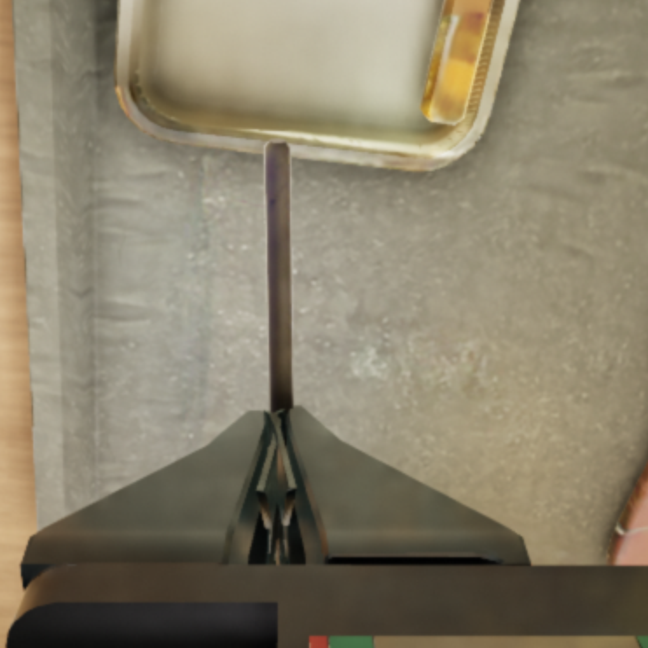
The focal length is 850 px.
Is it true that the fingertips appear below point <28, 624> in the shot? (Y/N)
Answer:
N
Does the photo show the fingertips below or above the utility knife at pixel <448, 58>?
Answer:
below
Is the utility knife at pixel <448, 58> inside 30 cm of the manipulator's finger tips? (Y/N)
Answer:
Y
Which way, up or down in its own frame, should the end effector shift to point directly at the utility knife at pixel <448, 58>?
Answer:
up
